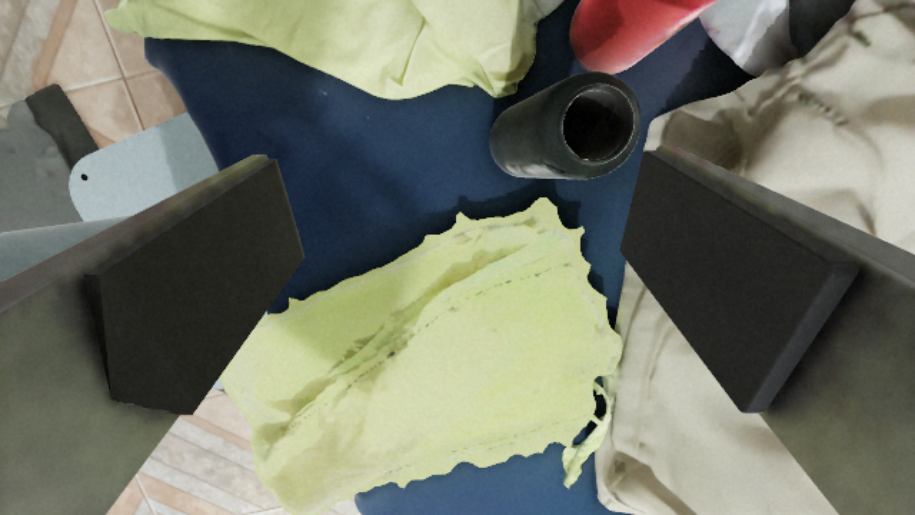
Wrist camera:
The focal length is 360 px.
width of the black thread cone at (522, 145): 0.05 meters
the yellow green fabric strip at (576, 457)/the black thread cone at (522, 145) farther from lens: the yellow green fabric strip
